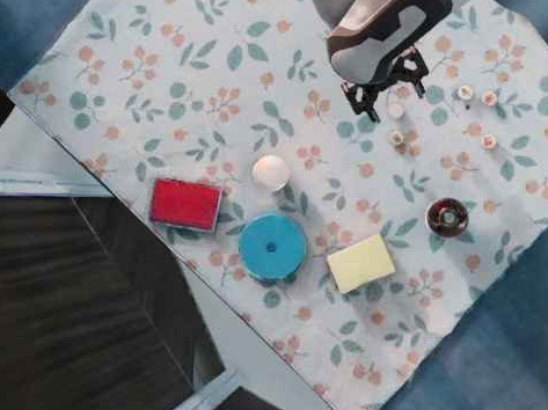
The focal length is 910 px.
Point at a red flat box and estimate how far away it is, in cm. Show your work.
Position in the image: (184, 196)
Endpoints: (150, 199), (217, 210)
Size in the image = sqrt((217 - 150)**2 + (210 - 199)**2) = 68 px
Actual size ~ 12.3 cm
Depth = focal length * actual size / size in the image = 910 * 12.3 / 68 = 164.6 cm
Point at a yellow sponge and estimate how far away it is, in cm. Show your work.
Position in the image: (346, 265)
Endpoints: (333, 275), (388, 252)
Size in the image = sqrt((388 - 333)**2 + (275 - 252)**2) = 60 px
Actual size ~ 10.1 cm
Depth = focal length * actual size / size in the image = 910 * 10.1 / 60 = 153.2 cm
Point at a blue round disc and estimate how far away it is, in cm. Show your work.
Position in the image: (284, 243)
Endpoints: (238, 247), (305, 247)
Size in the image = 305 - 238 = 67 px
Actual size ~ 11.8 cm
Depth = focal length * actual size / size in the image = 910 * 11.8 / 67 = 160.3 cm
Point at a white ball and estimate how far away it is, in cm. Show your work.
Position in the image: (275, 167)
Endpoints: (252, 173), (289, 173)
Size in the image = 289 - 252 = 37 px
Actual size ~ 6.3 cm
Depth = focal length * actual size / size in the image = 910 * 6.3 / 37 = 154.9 cm
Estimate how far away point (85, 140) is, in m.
1.660
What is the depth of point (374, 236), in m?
1.543
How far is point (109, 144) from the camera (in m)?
1.653
